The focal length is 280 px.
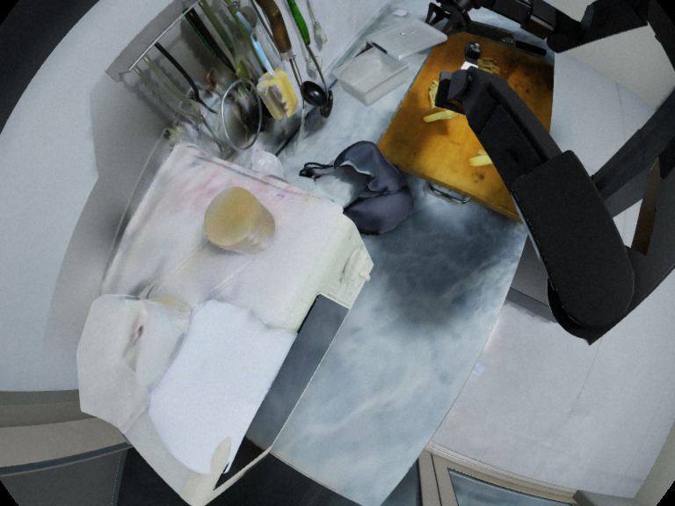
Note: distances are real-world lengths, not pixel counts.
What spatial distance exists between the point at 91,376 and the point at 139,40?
0.47 metres

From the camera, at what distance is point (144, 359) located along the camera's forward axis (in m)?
0.26

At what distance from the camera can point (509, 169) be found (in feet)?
0.92

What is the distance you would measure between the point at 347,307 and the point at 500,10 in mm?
862

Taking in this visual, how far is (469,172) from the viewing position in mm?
506

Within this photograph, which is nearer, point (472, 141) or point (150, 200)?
point (150, 200)

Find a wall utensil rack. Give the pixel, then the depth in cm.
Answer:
[162,24], 25.0 cm

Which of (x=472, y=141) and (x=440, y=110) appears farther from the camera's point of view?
(x=440, y=110)

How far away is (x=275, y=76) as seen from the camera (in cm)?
38.5

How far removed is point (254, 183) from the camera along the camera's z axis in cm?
31.8

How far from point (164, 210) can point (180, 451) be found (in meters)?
0.32

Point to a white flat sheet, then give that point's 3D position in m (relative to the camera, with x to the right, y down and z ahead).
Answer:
[192,441], at (-0.169, 0.219, 0.244)

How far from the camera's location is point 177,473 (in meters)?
0.25

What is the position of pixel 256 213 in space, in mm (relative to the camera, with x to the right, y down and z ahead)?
(-74, -36, 246)

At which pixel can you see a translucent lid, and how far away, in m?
[404, 45], 0.525 m

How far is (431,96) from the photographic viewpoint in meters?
0.56

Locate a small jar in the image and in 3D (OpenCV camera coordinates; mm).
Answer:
[231, 222], at (-98, -28, 247)

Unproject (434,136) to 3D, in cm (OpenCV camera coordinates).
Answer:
(20.8, -25.0, 54.1)

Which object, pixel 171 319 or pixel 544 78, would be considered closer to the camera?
pixel 171 319

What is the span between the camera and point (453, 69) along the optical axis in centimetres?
57.8

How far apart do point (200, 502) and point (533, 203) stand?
53.4cm
